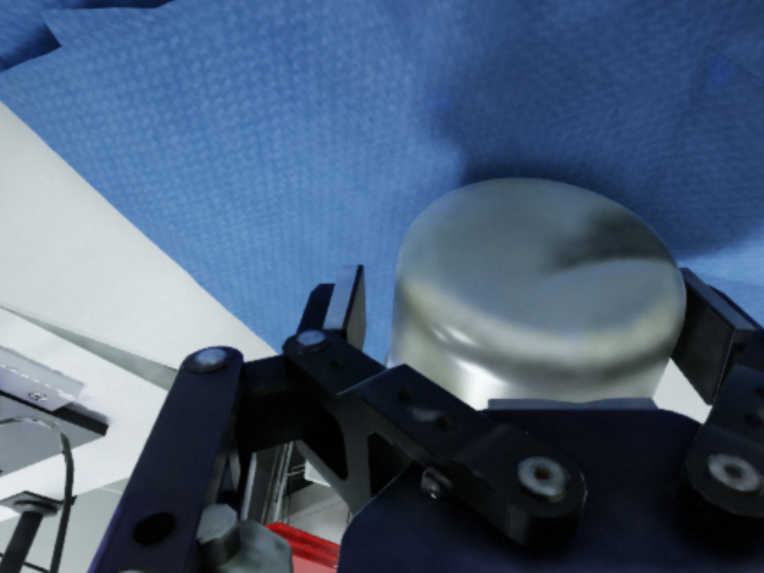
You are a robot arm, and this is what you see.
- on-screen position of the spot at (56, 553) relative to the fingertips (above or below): below
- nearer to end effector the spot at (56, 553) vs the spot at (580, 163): spot at (580, 163)
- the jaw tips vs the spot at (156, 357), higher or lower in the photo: higher
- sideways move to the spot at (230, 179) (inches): 3.3 left
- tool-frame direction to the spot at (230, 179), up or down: up
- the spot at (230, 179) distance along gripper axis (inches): 0.3
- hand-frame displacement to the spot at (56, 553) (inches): 9.9 left, 8.9 down, 3.4 forward
